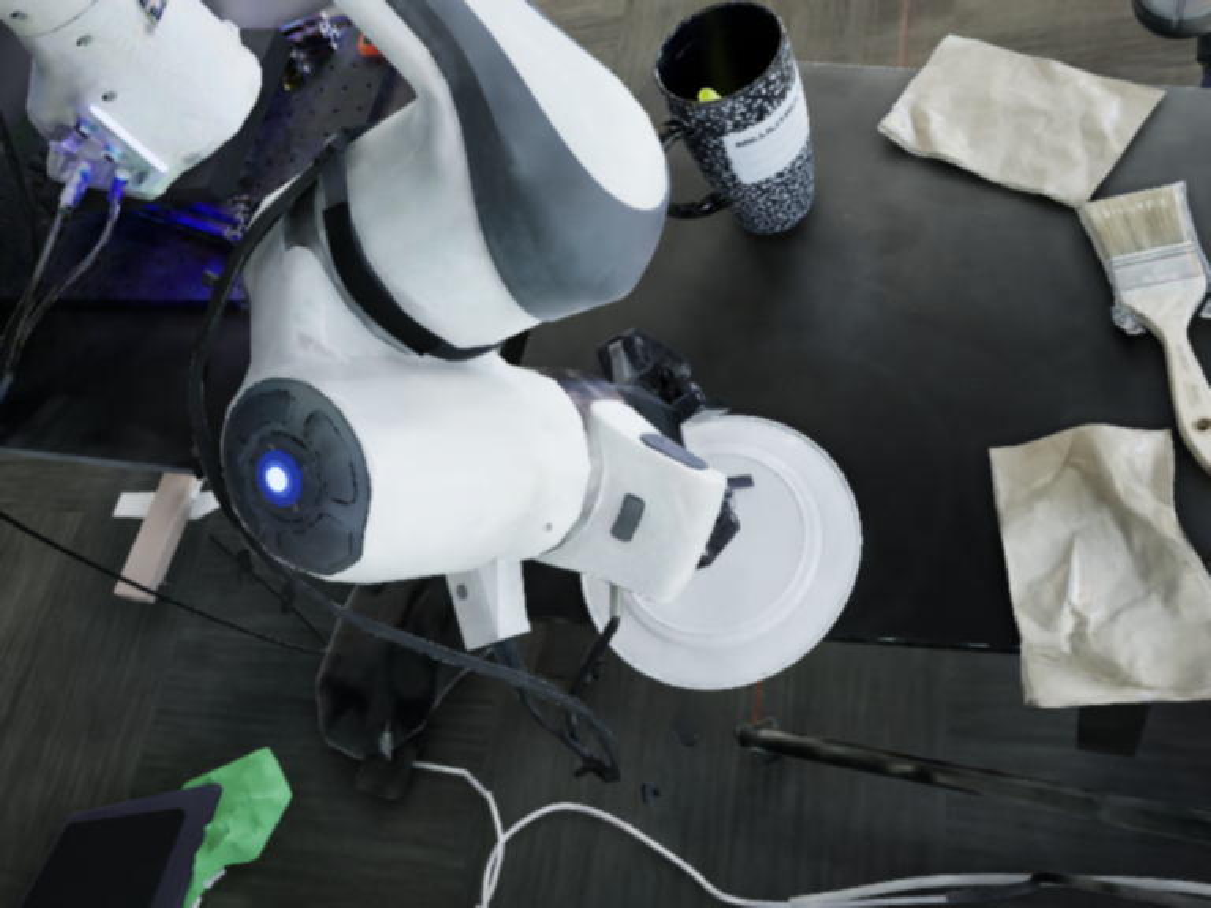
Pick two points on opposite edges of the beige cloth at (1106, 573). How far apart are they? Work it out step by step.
True size ≈ 15.8 cm
Endpoints: (1086, 425), (1125, 702)
Apparent size = √((1125 - 1086)² + (702 - 425)²) = 280 px
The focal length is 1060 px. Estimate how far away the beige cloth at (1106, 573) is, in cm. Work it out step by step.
Depth = focal length · true size / apparent size = 1060 · 15.8 / 280 = 59.8 cm
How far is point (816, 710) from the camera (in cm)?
132.5
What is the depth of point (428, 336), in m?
0.398
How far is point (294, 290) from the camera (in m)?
0.390
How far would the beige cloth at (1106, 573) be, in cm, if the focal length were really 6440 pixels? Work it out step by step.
Depth = focal length · true size / apparent size = 6440 · 15.8 / 280 = 363.4 cm
